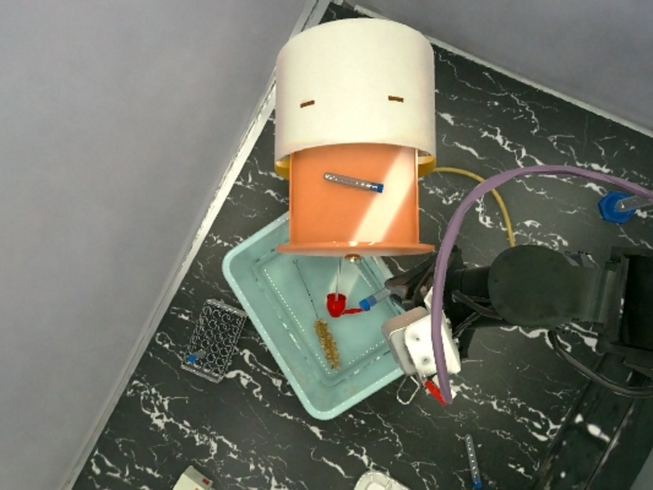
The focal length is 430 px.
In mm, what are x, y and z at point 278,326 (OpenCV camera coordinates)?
(-80, 136, 717)

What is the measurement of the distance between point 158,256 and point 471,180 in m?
0.566

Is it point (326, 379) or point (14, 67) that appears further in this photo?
point (326, 379)

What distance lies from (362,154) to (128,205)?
1.092 ft

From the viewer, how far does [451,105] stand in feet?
2.611

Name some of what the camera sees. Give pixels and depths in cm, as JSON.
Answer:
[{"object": "white drawer cabinet", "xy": [346, 124], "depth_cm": 54.9}, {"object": "clear graduated cylinder", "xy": [619, 205], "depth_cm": 73.2}, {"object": "brown test tube brush", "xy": [328, 349], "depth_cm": 75.8}, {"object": "blue capped test tube", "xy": [360, 184], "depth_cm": 59.5}, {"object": "clear test tube rack", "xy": [229, 322], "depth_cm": 76.5}]

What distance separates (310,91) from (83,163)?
0.957 feet

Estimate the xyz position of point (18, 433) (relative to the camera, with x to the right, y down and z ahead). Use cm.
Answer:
(-44.0, 26.9, 59.1)

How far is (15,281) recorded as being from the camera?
1.482 feet

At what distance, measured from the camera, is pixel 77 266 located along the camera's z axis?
54.0cm

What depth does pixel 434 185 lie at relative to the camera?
787 millimetres

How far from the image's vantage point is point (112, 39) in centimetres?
42.0

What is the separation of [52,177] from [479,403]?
0.719m

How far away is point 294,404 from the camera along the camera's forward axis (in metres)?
0.778

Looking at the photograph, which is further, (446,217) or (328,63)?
(446,217)

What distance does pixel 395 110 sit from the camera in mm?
558

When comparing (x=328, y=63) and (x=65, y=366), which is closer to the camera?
(x=328, y=63)

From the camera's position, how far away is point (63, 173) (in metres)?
0.443
